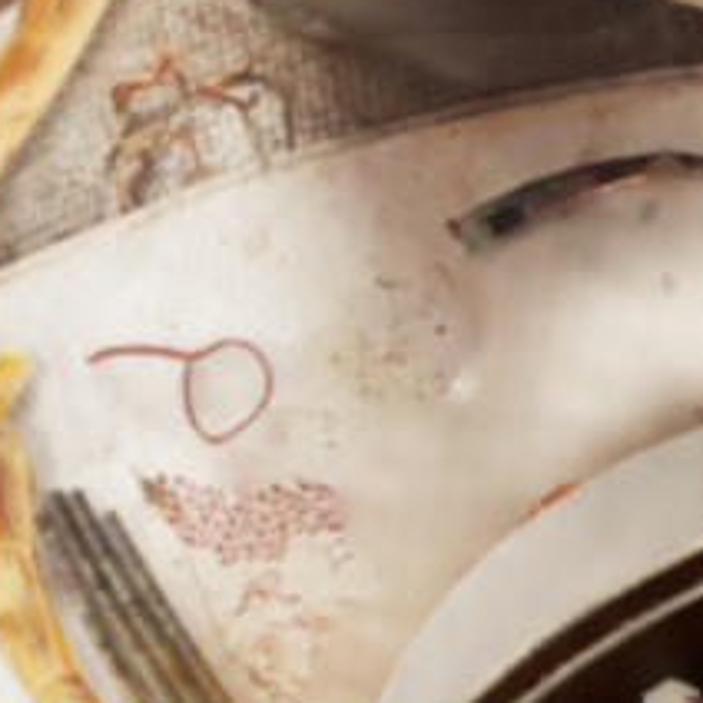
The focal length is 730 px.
Q1. Depth of the thin dark grey rods near 117,621 from the viewer?
A1. 0.147 m.

Q2. How far away does point 51,485 sit from the point where this was shot?
A2. 0.152 m.

Q3. Which one is more in the foreground, point 601,522 or point 694,266?
A3. Point 601,522.

Q4. closer to camera: point 635,465 or point 323,207?
A4. Point 635,465.

Q5. Give me the depth of point 353,253.
A5. 0.136 m.

